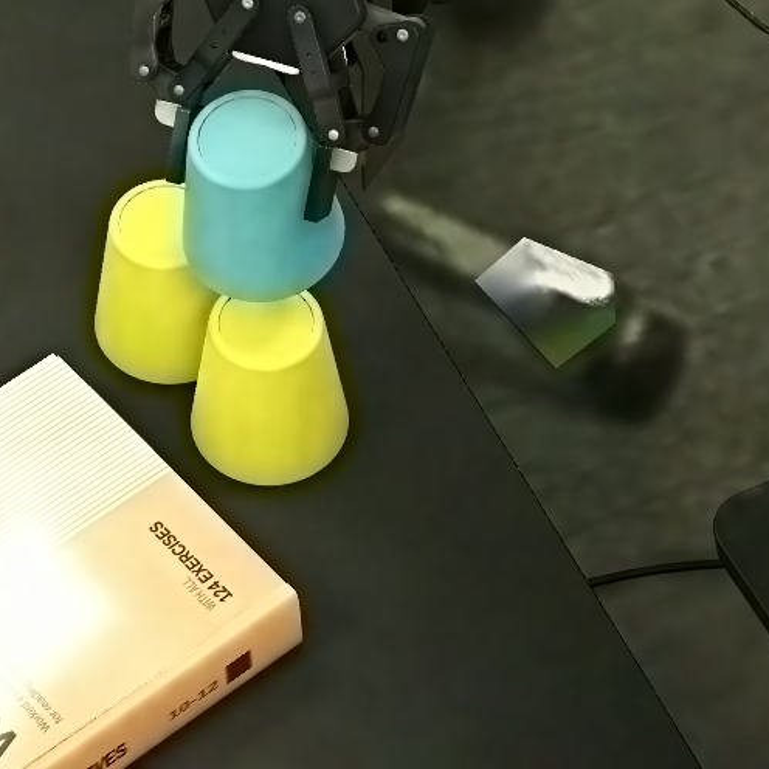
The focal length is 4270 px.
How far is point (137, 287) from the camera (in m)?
2.088
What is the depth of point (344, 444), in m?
2.103
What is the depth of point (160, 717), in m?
1.978
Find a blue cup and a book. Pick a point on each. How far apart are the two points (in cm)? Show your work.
Blue cup: pixel (278, 259), depth ≈ 199.4 cm
Book: pixel (6, 589), depth ≈ 200.7 cm
Difference in the image plane ≈ 20.2 cm
Depth difference = 200.7 - 199.4 = 1.3 cm
Total distance = sqrt(difference in the image plane^2 + depth difference^2) = sqrt(20.2^2 + 1.3^2) = 20.2 cm
